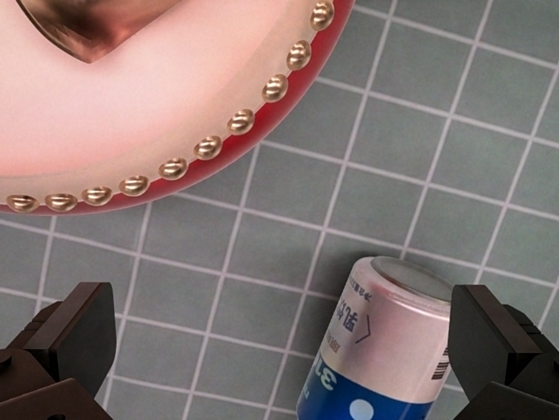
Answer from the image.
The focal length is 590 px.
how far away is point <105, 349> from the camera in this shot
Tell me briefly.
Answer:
Roughly 14.3 cm from the viewpoint.
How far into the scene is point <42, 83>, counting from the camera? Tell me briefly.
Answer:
Estimated at 17.1 cm.
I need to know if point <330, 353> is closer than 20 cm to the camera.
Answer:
No.
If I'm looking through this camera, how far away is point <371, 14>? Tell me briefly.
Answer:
Somewhere near 30.2 cm.
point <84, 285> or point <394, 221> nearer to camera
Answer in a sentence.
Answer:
I'd say point <84, 285>.
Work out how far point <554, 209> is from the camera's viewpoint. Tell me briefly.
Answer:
33.7 cm.
